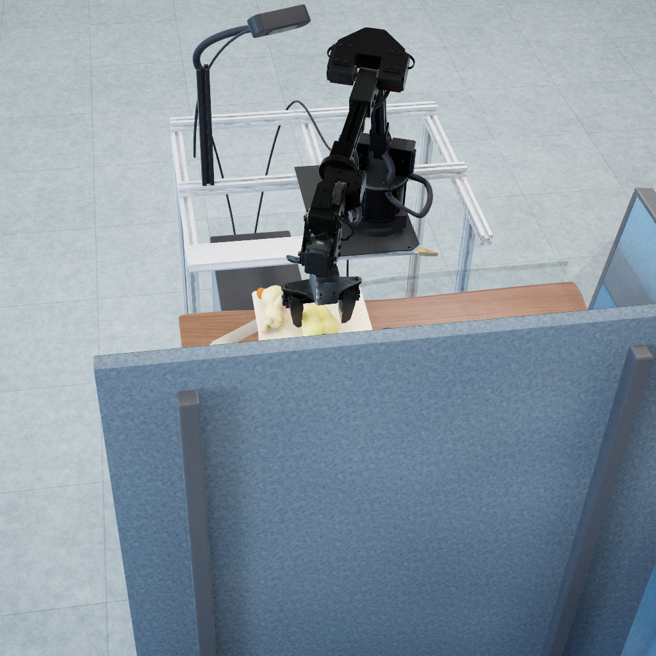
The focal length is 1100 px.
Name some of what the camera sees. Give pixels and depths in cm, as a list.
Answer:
- yellow duck (277, 314): 142.6 cm

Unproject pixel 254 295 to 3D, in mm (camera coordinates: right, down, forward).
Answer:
(-100, -44, 1489)

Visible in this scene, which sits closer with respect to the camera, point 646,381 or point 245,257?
point 646,381

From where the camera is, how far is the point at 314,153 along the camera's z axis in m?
1.986

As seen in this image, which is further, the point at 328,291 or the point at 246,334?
the point at 246,334

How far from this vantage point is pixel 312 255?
4.249 feet

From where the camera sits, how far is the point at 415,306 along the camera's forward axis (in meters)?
1.642

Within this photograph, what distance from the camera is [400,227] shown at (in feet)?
5.746

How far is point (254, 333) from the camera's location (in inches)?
62.45

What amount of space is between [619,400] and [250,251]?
2.244ft

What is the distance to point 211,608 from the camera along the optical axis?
1351 mm

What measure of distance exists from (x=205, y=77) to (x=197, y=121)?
0.292 m

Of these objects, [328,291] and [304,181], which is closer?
[328,291]

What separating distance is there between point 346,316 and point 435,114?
805mm

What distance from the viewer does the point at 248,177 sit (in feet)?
6.150

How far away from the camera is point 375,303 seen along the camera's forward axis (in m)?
1.645

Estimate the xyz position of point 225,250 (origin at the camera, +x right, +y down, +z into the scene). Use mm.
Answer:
(-160, -120, 1714)

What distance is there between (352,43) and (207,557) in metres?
0.676
